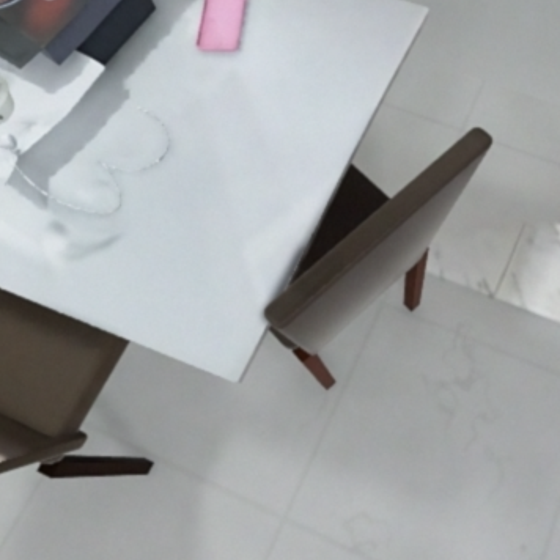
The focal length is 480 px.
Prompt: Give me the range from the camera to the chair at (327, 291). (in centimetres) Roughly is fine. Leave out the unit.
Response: 63

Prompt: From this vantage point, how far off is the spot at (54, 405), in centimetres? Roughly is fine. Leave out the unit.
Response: 111

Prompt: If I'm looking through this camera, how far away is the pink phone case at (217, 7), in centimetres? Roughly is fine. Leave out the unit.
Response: 102

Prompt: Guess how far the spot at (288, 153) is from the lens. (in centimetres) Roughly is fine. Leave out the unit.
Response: 87

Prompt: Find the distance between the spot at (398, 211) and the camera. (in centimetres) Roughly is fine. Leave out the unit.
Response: 63

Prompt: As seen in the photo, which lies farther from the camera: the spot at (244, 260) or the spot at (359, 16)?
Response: spot at (359, 16)

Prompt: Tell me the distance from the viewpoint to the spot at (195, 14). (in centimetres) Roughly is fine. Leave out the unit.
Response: 103

